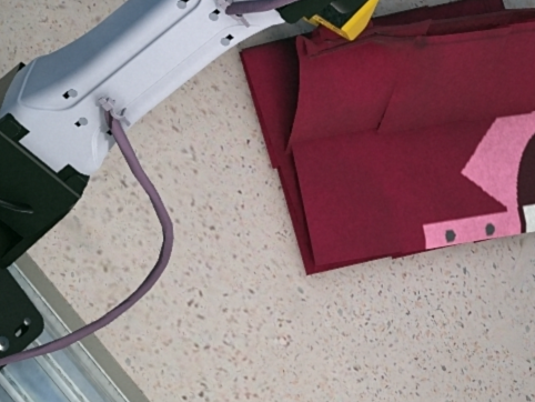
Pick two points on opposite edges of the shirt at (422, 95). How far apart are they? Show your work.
Physical size: about 16.6 cm
Edges: (406, 10), (451, 246)
Size in pixels = sqrt((451 - 406)^2 + (246 - 10)^2) = 240 px
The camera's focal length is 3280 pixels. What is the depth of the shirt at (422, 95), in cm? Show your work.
Depth = focal length * physical size / size in pixels = 3280 * 16.6 / 240 = 226.9 cm
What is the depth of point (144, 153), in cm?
210.6
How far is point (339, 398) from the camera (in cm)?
214.6
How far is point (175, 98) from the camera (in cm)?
213.1
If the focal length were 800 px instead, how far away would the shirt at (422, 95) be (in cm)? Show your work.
Depth = focal length * physical size / size in pixels = 800 * 16.6 / 240 = 55.3 cm
